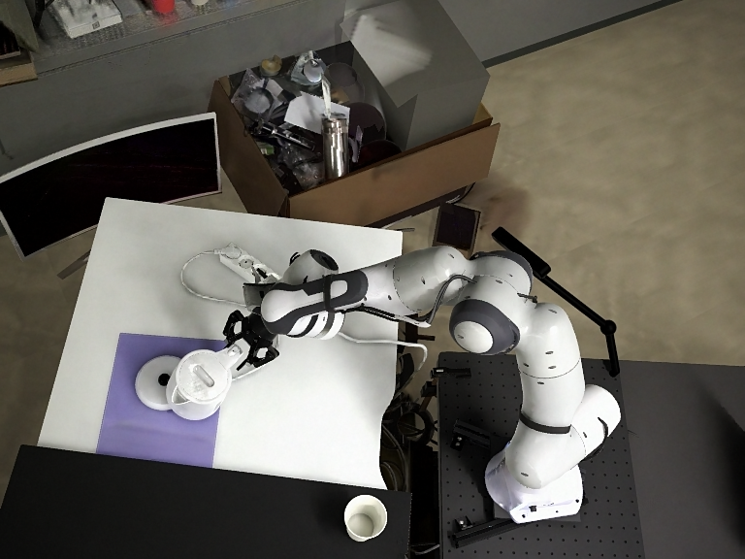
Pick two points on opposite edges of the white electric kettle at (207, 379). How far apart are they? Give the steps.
Physical size ≈ 12.2 cm
Opposite edges: (177, 364), (228, 390)
Size in pixels = √((228 − 177)² + (390 − 364)²) = 57 px
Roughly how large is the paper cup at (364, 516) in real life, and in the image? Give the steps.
Physical size ≈ 9.2 cm
Opposite edges: (357, 497), (373, 537)
Size in pixels = √((373 − 357)² + (537 − 497)²) = 43 px
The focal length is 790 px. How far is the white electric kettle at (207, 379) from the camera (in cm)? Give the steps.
Distance from the camera = focal length × physical size ÷ size in pixels = 790 × 12.2 ÷ 57 = 169.1 cm
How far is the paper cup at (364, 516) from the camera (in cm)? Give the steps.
Distance from the camera = focal length × physical size ÷ size in pixels = 790 × 9.2 ÷ 43 = 169.0 cm
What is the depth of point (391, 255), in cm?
213.9
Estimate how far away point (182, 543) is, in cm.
170.5
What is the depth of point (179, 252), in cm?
206.4
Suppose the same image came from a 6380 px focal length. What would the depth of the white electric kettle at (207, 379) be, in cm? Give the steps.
Distance from the camera = focal length × physical size ÷ size in pixels = 6380 × 12.2 ÷ 57 = 1365.5 cm
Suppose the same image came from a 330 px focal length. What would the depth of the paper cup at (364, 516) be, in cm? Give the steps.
Distance from the camera = focal length × physical size ÷ size in pixels = 330 × 9.2 ÷ 43 = 70.6 cm
